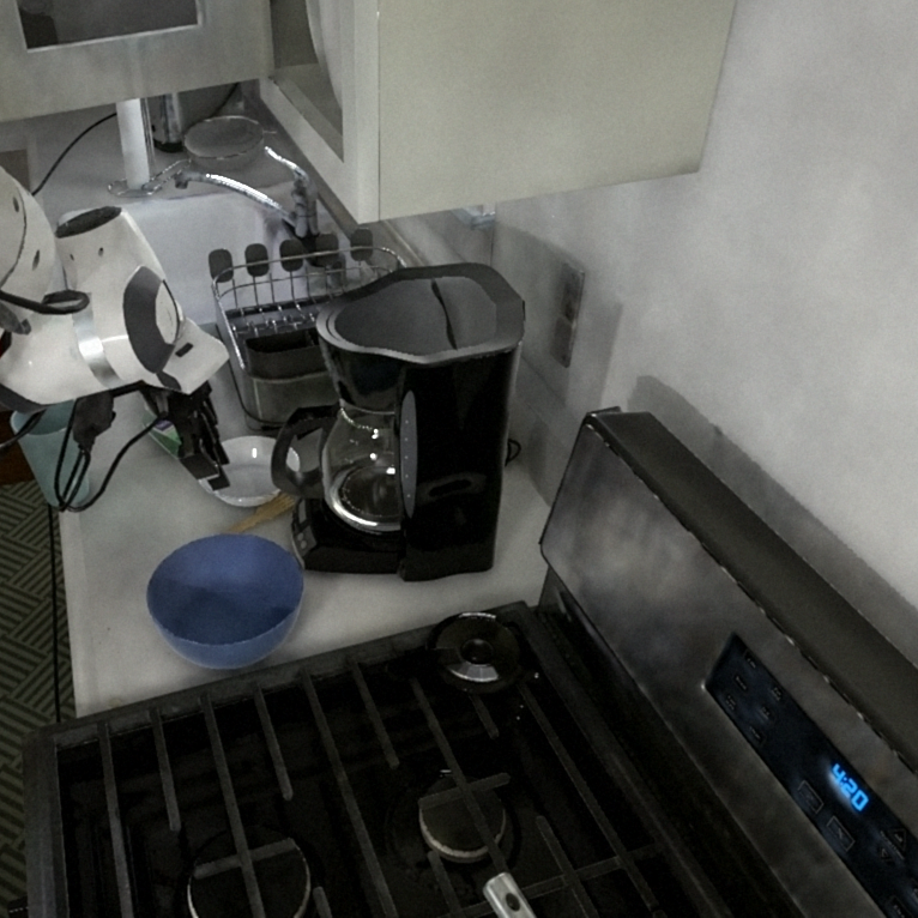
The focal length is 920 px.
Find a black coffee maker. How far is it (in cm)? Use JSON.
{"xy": [451, 328], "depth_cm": 94.0}
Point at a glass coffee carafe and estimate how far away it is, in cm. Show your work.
Position in the image: (366, 459)
Edges: (335, 402), (335, 514)
Apparent span = 514 - 402 = 112 px
Physical span ~ 13.5 cm
Distance = focal length * physical span / apparent span = 920 * 13.5 / 112 = 110.9 cm
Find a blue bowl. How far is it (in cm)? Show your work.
Position in the image: (254, 592)
Edges: (146, 601), (301, 601)
Apparent span = 301 - 146 = 155 px
Physical span ~ 17.0 cm
Distance = focal length * physical span / apparent span = 920 * 17.0 / 155 = 100.9 cm
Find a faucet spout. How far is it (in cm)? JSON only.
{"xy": [288, 216], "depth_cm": 178.8}
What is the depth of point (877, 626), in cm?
73.7
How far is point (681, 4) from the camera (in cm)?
73.3
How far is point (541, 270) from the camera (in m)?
1.175
